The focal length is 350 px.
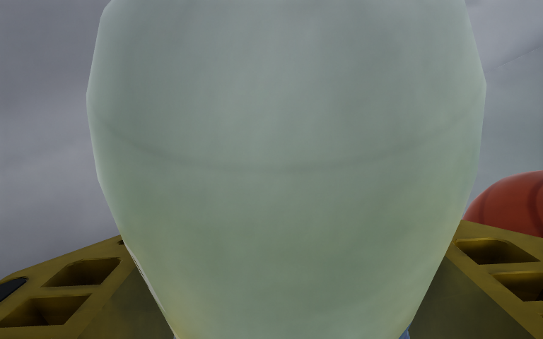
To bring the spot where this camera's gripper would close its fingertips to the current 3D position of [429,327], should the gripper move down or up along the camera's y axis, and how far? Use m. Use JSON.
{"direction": "down", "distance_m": 0.017}

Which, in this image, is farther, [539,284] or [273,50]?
[539,284]

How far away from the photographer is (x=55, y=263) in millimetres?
72

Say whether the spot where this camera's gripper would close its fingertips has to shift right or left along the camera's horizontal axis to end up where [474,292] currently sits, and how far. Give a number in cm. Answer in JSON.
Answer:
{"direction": "right", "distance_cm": 3.0}

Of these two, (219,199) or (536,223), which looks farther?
(536,223)

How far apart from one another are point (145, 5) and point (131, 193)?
1.9cm

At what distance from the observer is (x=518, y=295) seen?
0.06 m

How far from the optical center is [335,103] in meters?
0.03

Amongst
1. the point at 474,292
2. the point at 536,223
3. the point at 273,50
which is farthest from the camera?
the point at 536,223

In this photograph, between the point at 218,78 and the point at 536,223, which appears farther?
the point at 536,223

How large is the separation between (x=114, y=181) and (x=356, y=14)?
31 millimetres

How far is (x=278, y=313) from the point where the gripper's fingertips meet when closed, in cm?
5.6

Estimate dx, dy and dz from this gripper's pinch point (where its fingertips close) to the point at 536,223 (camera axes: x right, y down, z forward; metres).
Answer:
(0.073, -0.001, 0.004)

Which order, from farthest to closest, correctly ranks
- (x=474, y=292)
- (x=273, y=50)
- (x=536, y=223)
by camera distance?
(x=536, y=223) > (x=474, y=292) > (x=273, y=50)

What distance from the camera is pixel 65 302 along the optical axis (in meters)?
0.06

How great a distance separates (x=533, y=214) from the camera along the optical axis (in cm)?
10.3

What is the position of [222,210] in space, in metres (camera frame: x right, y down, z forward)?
(-0.005, 0.004, 0.033)

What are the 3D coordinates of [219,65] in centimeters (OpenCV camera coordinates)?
(-0.4, -0.9, 3.0)

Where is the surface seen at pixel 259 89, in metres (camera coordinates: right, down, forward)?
(-0.001, -0.007, 0.029)

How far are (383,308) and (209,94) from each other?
0.04 meters

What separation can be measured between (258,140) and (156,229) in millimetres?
16

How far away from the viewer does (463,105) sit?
0.04 metres

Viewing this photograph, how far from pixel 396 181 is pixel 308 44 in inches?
0.59

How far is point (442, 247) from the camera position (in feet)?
0.15

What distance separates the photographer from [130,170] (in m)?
0.04

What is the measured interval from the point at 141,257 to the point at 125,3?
1.20 inches

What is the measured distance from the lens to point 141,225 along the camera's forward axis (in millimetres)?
40
